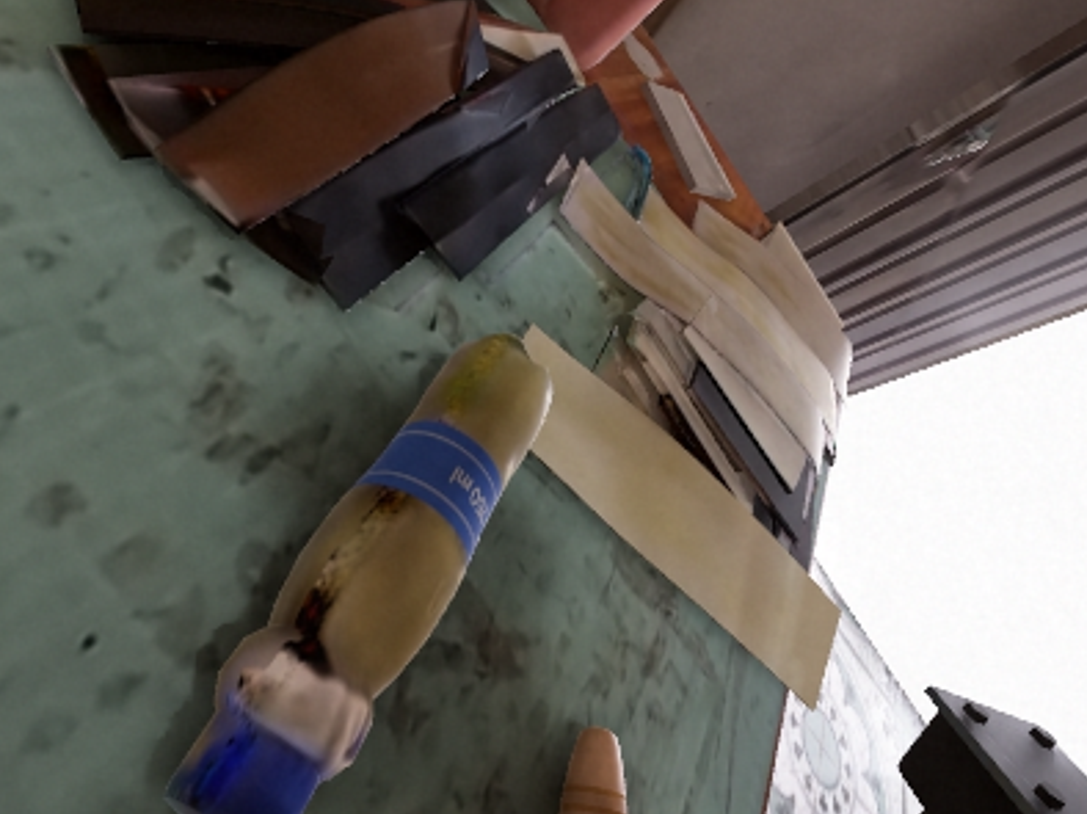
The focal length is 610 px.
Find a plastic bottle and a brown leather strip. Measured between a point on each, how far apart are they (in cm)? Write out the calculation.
Plastic bottle: pixel (456, 453), depth ≈ 20.2 cm
Brown leather strip: pixel (268, 150), depth ≈ 24.1 cm
Difference across the image ≈ 13.8 cm
Depth difference = 24.1 − 20.2 = 3.9 cm
Straight-line distance = √(difference across the image² + depth difference²) = √(13.8² + 3.9²) = 14.3 cm
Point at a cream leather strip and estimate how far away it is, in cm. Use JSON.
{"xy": [768, 616], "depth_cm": 35.2}
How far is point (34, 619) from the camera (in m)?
0.151
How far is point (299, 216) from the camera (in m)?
0.247
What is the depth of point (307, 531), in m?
0.205
